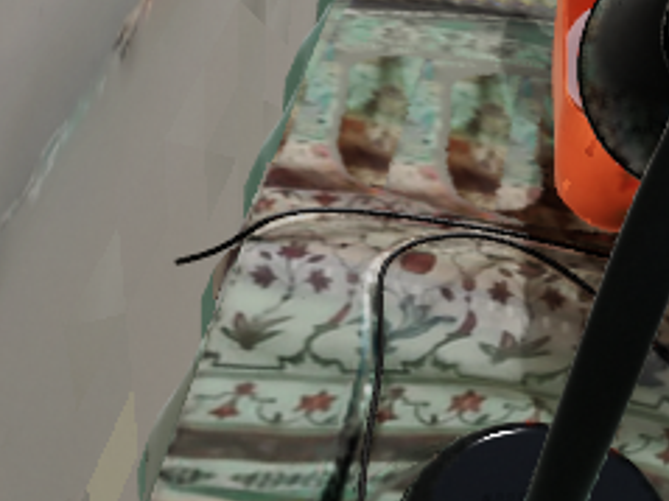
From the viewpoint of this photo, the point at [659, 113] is 19.7 in away.
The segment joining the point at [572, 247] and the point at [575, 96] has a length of 4.8 in.
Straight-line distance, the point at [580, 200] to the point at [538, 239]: 2.0 in.
